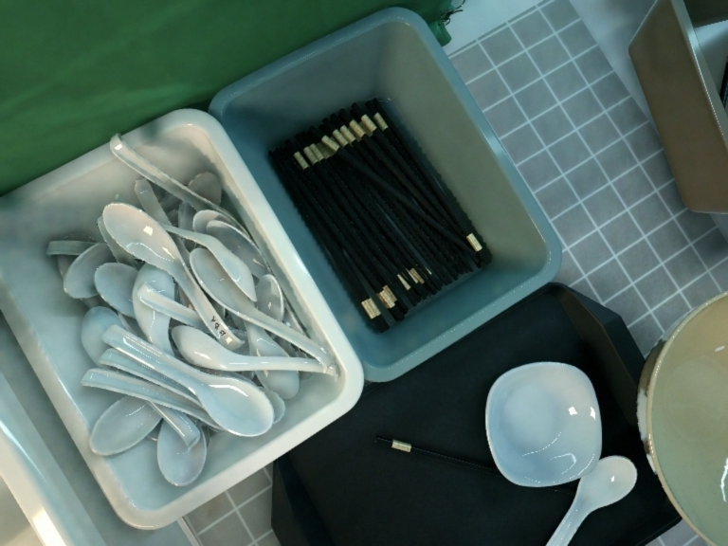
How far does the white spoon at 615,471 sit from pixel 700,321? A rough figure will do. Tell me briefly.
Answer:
roughly 19 cm
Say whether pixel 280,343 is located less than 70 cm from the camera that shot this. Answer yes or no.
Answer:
Yes.
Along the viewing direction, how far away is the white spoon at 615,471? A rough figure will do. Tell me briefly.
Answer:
39 cm.
